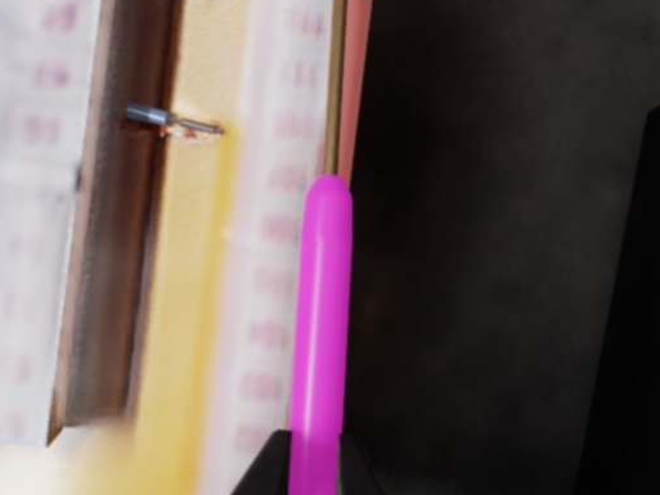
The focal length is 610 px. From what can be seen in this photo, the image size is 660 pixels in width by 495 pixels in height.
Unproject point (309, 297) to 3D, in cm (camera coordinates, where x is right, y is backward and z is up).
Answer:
(-0.4, -10.5, -0.9)

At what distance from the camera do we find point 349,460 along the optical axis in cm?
9.3

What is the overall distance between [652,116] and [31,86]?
2.426ft

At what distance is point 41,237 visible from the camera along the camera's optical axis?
0.345ft

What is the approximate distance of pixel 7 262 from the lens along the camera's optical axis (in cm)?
10.5

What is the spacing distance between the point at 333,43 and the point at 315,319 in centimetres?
5.0

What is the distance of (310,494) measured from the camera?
10.2 centimetres

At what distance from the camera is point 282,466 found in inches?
3.56

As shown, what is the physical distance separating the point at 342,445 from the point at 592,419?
0.678 m

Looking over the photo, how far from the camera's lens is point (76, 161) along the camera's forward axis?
10.6cm

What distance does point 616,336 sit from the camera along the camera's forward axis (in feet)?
2.200

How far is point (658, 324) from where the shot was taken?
0.587 metres

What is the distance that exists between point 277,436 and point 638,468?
57.7 cm

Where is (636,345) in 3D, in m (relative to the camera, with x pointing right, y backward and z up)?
(0.314, -0.621, -0.101)

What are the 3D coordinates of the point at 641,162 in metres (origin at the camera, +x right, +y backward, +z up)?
(0.359, -0.707, 0.097)

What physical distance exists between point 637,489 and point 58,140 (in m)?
0.611

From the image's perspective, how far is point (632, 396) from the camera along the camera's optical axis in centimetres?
60.6

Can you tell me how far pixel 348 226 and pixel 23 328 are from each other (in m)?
0.058
